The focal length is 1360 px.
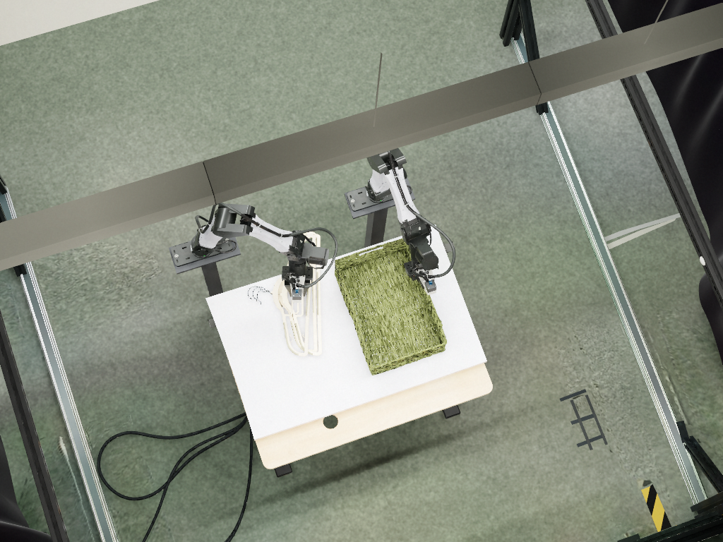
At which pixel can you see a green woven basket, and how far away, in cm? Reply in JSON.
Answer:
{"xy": [385, 265], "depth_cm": 453.4}

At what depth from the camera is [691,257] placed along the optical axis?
5.269 metres

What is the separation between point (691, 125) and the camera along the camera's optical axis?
5182mm

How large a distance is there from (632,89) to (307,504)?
6.207 ft

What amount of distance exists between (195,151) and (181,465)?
1.247m

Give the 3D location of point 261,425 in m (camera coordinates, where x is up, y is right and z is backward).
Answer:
(-0.499, -0.323, -4.381)

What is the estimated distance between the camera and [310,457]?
500.2 centimetres

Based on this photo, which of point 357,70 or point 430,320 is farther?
point 357,70

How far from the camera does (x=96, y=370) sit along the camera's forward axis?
5.081m

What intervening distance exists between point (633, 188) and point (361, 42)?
1241mm

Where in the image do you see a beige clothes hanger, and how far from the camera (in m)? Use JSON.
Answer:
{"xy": [276, 286], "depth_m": 4.499}

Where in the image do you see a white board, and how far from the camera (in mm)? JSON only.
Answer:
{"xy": [270, 404], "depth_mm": 4402}

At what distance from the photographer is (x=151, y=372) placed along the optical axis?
5.084 metres

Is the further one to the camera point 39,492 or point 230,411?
point 230,411

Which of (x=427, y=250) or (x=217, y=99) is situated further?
(x=217, y=99)

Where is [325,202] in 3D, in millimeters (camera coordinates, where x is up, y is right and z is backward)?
(269, -140, -5303)

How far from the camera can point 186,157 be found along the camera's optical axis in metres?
5.346

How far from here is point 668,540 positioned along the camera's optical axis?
4.218 metres

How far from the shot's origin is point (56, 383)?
503.6cm

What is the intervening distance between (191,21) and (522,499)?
232.1 centimetres
